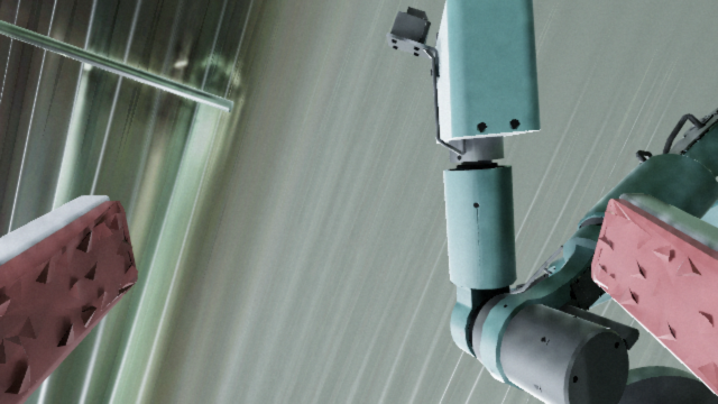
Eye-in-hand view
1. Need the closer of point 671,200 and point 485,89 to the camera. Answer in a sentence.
Of point 485,89 and point 671,200, the one nearer the lens is point 485,89.
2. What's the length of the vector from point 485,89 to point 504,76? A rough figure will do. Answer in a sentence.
Point 485,89 and point 504,76 are 1 cm apart.
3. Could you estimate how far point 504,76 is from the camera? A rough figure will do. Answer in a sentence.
The distance between the lens and point 504,76 is 20 cm.
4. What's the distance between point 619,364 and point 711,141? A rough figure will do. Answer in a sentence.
The distance separating point 619,364 and point 711,141 is roughly 23 cm.
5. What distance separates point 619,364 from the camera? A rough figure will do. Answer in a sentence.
Point 619,364 has a depth from the camera of 22 cm.
